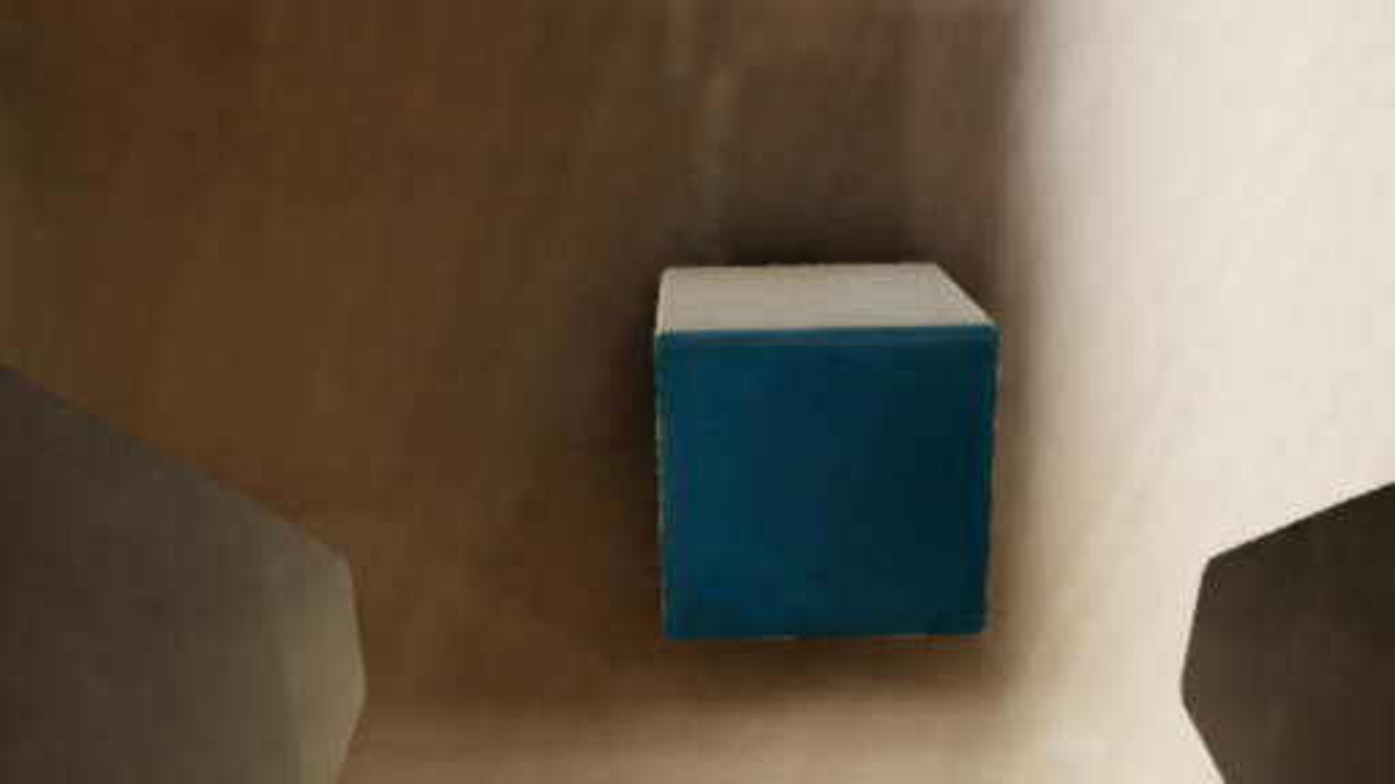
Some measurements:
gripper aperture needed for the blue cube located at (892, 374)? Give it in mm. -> about 29 mm
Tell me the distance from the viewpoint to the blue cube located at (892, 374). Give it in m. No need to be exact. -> about 0.11 m
